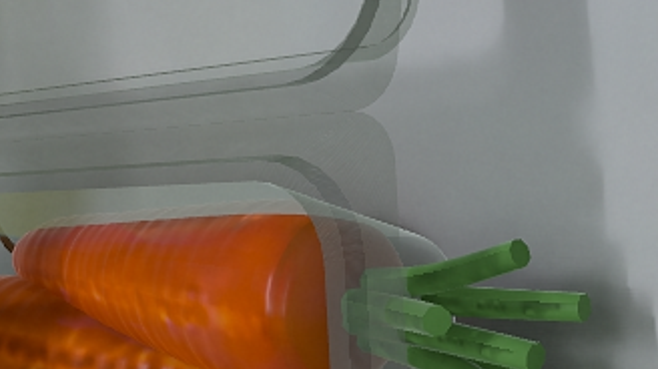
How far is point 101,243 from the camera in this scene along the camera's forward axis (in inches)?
12.54

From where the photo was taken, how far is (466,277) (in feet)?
0.801

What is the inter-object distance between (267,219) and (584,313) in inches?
3.03

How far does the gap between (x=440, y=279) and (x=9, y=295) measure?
0.489 feet

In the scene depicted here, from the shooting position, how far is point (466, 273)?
0.244 m

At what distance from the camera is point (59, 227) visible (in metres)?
0.344

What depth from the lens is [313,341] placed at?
0.262m

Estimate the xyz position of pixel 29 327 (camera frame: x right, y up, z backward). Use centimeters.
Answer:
(-8.2, -3.9, -33.2)

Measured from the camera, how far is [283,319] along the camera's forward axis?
26.2 cm

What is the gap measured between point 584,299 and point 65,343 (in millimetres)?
150

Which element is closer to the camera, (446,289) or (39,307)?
(446,289)

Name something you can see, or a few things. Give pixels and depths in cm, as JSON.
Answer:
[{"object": "orange carrot", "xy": [225, 273], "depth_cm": 27.2}]

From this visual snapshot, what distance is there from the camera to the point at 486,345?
0.234m

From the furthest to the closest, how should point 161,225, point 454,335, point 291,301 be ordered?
point 161,225 → point 291,301 → point 454,335

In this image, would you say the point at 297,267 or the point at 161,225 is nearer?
the point at 297,267

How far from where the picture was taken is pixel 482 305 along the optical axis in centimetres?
25.2

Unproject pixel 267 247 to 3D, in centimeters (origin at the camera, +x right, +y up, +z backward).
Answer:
(-1.4, -1.4, -26.8)
